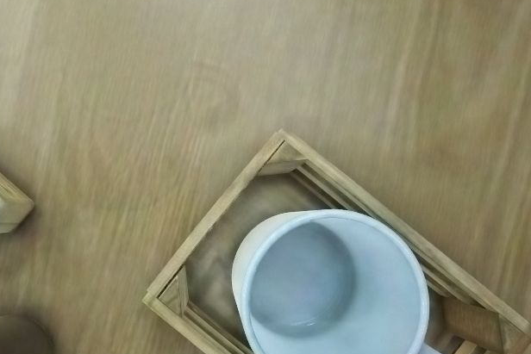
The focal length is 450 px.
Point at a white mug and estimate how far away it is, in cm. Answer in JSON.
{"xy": [327, 280], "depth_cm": 27.0}
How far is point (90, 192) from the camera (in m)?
0.283
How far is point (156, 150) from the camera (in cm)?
28.4
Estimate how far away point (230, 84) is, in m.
0.285
